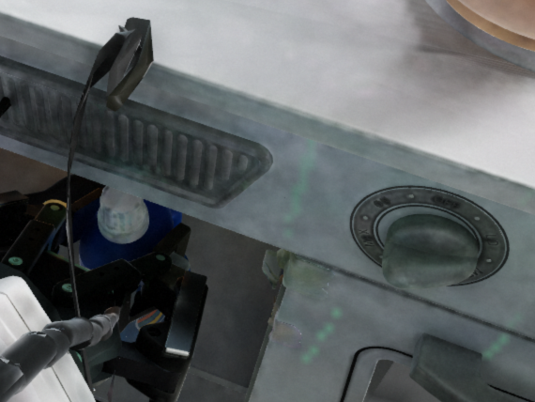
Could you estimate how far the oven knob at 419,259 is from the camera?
10.0 inches
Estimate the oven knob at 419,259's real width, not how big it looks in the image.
1.3 inches
